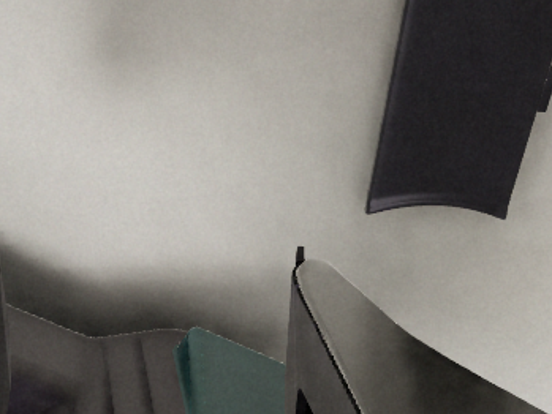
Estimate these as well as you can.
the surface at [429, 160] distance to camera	188 mm
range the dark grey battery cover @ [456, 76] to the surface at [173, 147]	43 mm
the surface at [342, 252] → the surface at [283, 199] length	16 mm
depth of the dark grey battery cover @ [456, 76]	176 mm
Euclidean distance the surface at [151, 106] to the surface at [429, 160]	42 mm
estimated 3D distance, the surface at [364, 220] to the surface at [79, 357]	52 mm
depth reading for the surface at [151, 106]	182 mm
